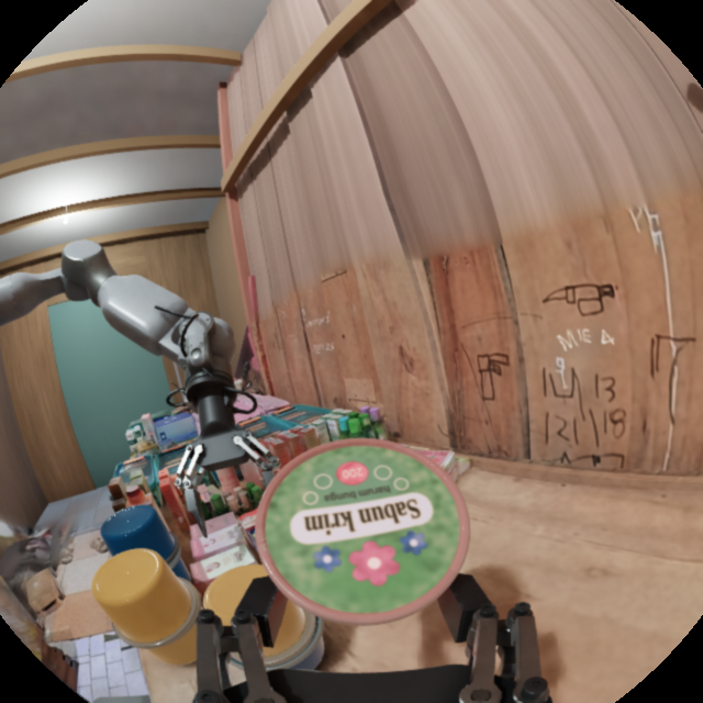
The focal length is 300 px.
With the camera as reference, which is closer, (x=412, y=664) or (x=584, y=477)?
(x=412, y=664)

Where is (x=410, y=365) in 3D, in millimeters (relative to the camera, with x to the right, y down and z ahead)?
(125, 29, 637)

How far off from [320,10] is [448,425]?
125.0cm

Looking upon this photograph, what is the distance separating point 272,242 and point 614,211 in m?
1.066

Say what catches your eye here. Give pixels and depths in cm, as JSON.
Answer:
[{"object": "large yellow tub", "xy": [159, 611], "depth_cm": 16.7}, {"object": "soap box", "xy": [202, 551], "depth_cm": 31.1}]

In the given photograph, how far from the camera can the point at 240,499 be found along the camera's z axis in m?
0.462

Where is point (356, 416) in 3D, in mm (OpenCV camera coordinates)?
(11, 141, 641)

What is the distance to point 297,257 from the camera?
38.19 inches

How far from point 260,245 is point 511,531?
4.011ft

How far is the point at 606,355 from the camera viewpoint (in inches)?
13.31

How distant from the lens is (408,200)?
1.814 ft

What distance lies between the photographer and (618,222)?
277 millimetres

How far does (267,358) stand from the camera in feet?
4.393

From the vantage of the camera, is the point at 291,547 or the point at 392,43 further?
the point at 392,43

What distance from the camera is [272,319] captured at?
1202 millimetres

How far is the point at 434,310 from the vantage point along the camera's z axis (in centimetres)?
57.7

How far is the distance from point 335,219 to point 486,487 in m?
0.702

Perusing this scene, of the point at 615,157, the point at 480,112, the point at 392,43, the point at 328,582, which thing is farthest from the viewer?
the point at 392,43
